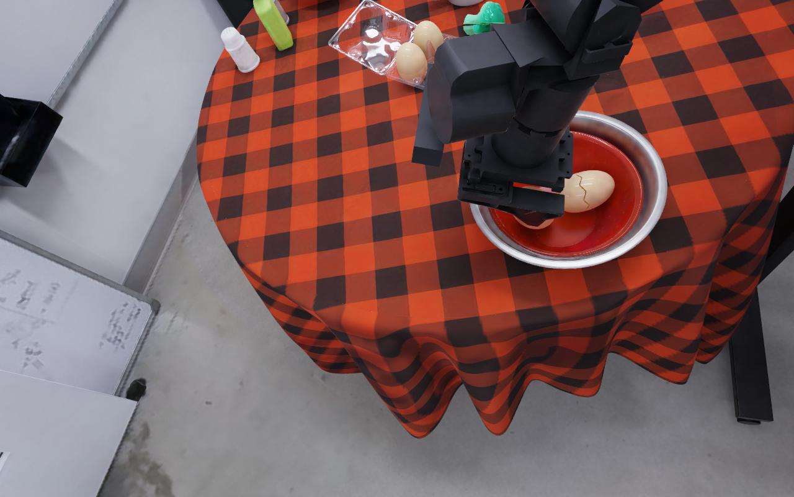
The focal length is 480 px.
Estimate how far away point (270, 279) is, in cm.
65.2
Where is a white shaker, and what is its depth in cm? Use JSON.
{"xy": [232, 46], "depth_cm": 82.2}
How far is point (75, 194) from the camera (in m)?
1.410
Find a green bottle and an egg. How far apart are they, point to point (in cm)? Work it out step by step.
Green bottle: at (275, 30), depth ≈ 82.9 cm
Egg: at (406, 59), depth ≈ 68.9 cm
Offset across the image ≈ 24.7 cm
Depth offset = 82.9 − 68.9 = 14.0 cm
Distance = √(offset across the image² + depth offset²) = √(24.7² + 14.0²) = 28.4 cm
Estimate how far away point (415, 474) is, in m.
1.182
